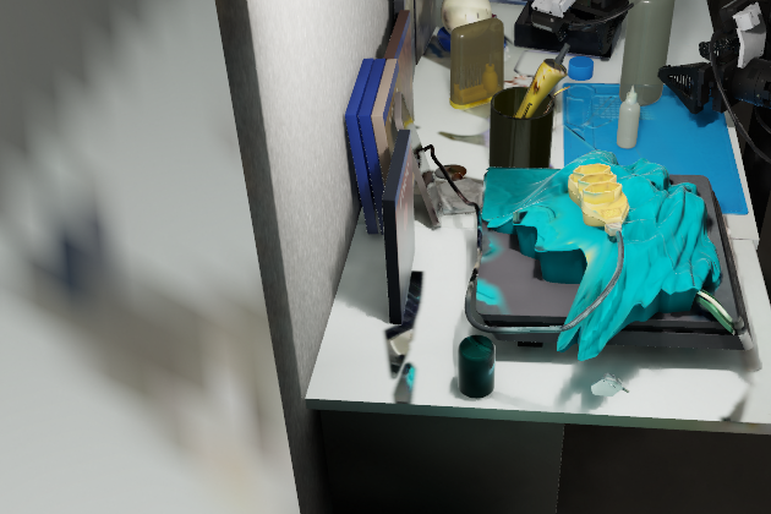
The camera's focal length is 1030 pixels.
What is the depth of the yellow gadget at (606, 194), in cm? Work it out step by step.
True size ≈ 4.7 cm
Edges: (581, 209), (621, 186)
Apparent size = √((621 − 581)² + (209 − 186)²) = 46 px
Depth = focal length × true size ÷ apparent size = 1030 × 4.7 ÷ 46 = 105.2 cm
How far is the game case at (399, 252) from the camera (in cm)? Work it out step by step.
True size ≈ 20.0 cm
Edges: (395, 140), (402, 323)
Apparent size = √((402 − 395)² + (323 − 140)²) = 183 px
Depth = focal length × true size ÷ apparent size = 1030 × 20.0 ÷ 183 = 112.6 cm
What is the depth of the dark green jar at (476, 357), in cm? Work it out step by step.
True size ≈ 6.6 cm
Edges: (476, 335), (476, 398)
Apparent size = 398 − 335 = 63 px
Depth = focal length × true size ÷ apparent size = 1030 × 6.6 ÷ 63 = 107.9 cm
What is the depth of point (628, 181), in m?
1.122
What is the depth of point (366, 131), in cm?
117.4
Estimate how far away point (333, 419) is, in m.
1.111
